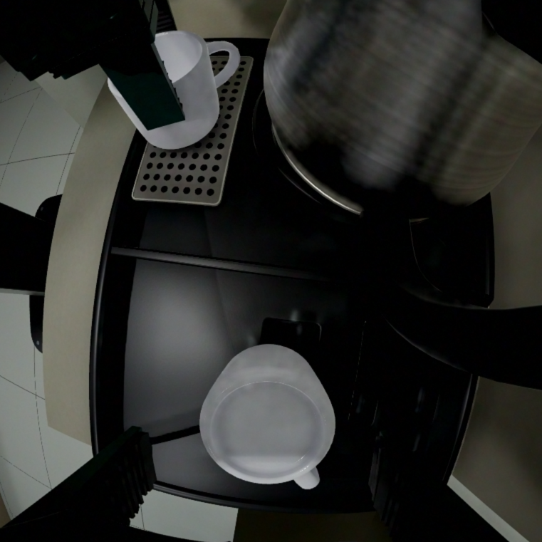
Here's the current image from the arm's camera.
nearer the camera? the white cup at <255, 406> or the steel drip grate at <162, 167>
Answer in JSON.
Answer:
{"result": "white cup"}
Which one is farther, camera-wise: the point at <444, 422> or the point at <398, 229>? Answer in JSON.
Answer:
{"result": "point at <444, 422>"}
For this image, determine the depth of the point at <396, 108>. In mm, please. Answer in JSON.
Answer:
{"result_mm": 75}
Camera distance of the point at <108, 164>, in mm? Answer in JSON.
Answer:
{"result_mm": 221}
